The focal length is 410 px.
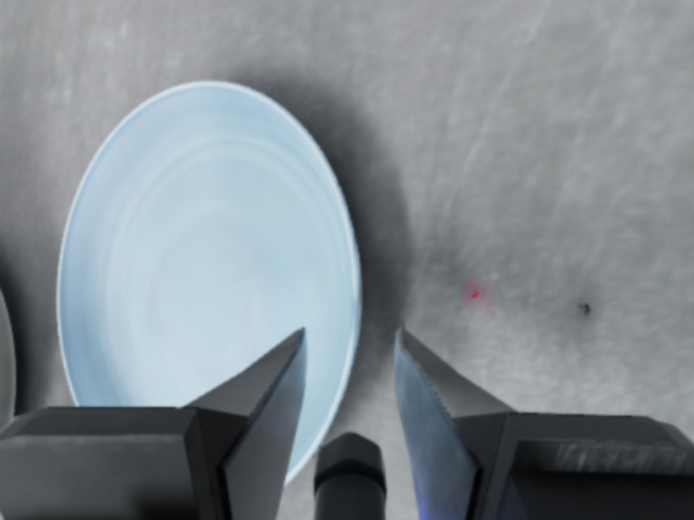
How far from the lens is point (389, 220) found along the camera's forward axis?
172mm

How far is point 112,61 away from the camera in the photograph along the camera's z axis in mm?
278

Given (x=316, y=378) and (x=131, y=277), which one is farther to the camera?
(x=131, y=277)

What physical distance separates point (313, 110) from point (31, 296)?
10.48 inches

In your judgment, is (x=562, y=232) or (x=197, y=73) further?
(x=197, y=73)

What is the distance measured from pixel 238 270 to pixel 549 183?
14.2cm

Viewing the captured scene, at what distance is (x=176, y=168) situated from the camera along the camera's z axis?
23.2 cm

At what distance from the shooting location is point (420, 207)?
0.166 metres

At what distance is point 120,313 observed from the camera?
24.9 cm

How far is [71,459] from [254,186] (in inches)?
6.45

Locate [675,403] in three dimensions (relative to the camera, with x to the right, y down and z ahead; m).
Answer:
(0.100, 0.044, 0.119)

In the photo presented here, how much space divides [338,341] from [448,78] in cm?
11.3

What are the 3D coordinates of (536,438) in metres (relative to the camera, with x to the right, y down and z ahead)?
(0.025, 0.024, 0.052)

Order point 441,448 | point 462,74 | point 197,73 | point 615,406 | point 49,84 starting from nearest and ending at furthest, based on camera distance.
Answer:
1. point 441,448
2. point 615,406
3. point 462,74
4. point 197,73
5. point 49,84

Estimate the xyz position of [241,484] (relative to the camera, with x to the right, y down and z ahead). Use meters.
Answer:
(-0.018, 0.040, 0.070)

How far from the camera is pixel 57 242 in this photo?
299mm

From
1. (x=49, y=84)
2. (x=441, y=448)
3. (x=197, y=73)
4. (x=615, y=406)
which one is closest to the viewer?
(x=441, y=448)

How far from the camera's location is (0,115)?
1.153ft

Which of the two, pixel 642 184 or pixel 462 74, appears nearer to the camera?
pixel 642 184

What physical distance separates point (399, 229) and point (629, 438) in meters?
0.124

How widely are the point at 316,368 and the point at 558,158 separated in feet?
0.408

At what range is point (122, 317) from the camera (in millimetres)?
248

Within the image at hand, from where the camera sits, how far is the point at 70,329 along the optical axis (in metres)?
0.240
